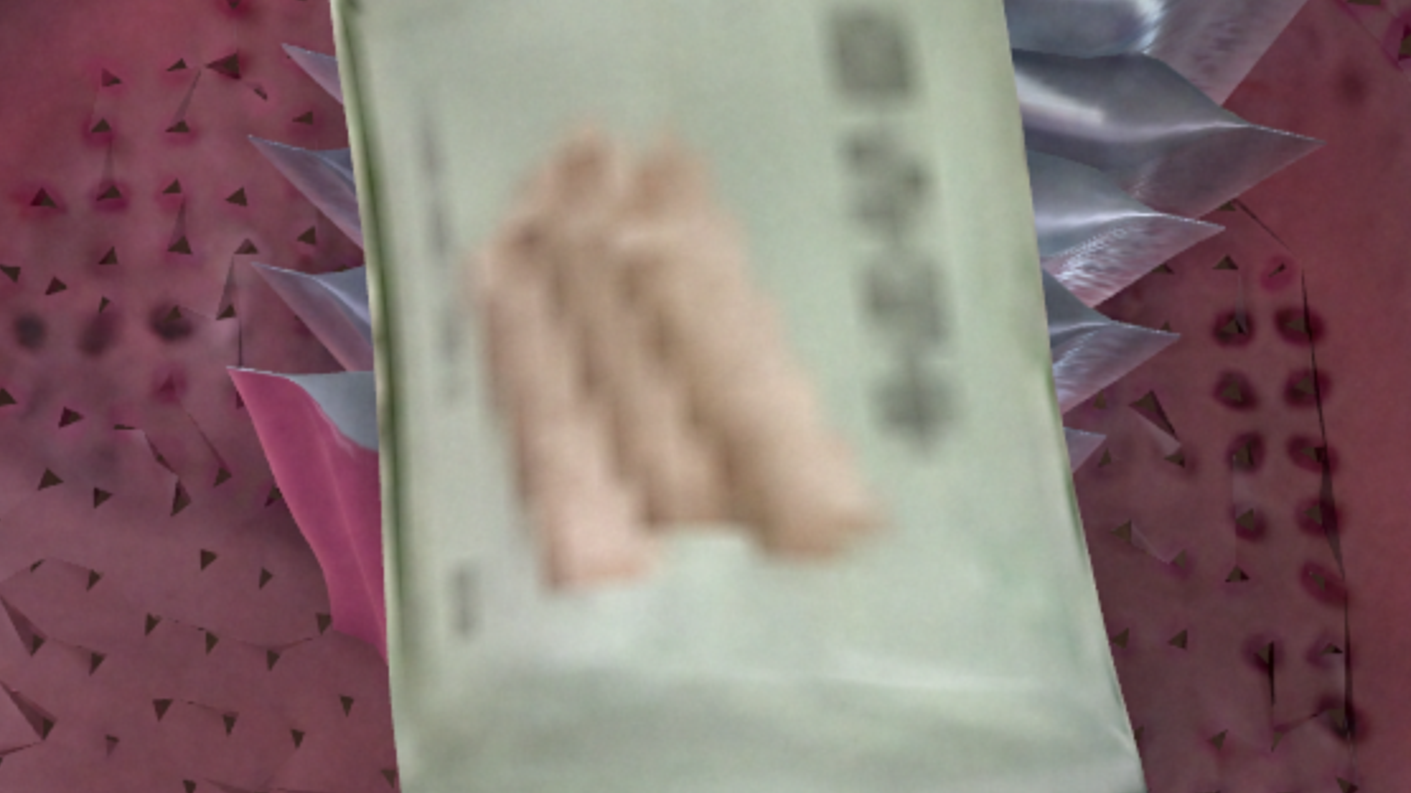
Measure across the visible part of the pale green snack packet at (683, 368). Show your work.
Actual size ≈ 5.5 cm
Opposite edges: (376, 397), (1049, 335)
Size in the image = √((1049 − 376)² + (397 − 335)²) = 676 px
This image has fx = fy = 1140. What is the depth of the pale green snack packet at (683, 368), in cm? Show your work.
Distance from the camera = focal length × actual size / size in the image = 1140 × 5.5 / 676 = 9.3 cm
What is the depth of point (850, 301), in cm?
8.8
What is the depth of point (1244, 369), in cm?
15.1
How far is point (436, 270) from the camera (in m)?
0.092
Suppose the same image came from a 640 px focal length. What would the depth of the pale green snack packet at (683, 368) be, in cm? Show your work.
Distance from the camera = focal length × actual size / size in the image = 640 × 5.5 / 676 = 5.2 cm
